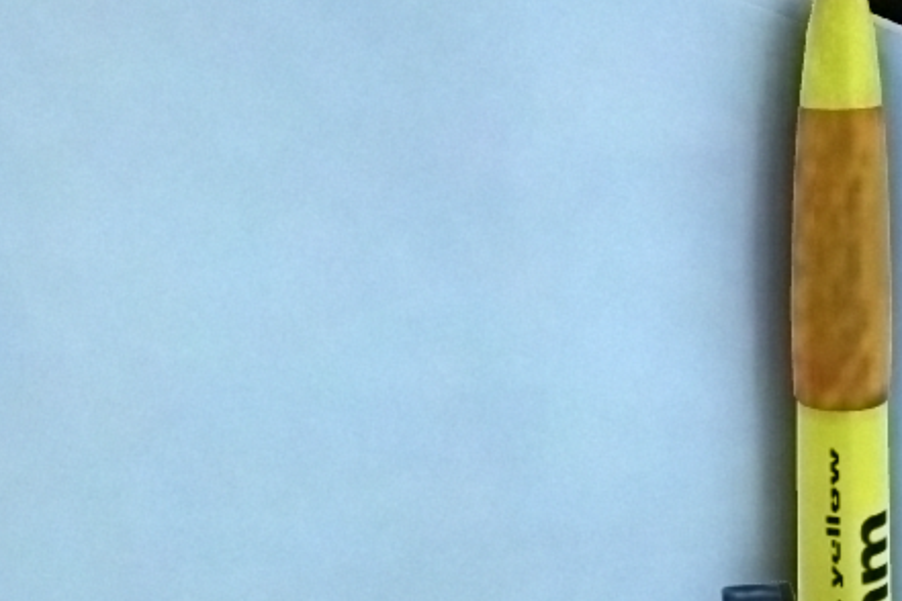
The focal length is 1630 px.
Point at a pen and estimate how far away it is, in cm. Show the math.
Position in the image: (839, 575)
Edge pixels: (797, 422), (887, 422)
Size in the image = 887 − 797 = 90 px
Real size ≈ 1.1 cm
Distance from the camera = focal length × real size ÷ size in the image = 1630 × 1.1 ÷ 90 = 19.9 cm
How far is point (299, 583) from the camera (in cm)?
21.1
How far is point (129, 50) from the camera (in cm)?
19.5
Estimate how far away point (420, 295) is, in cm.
20.2
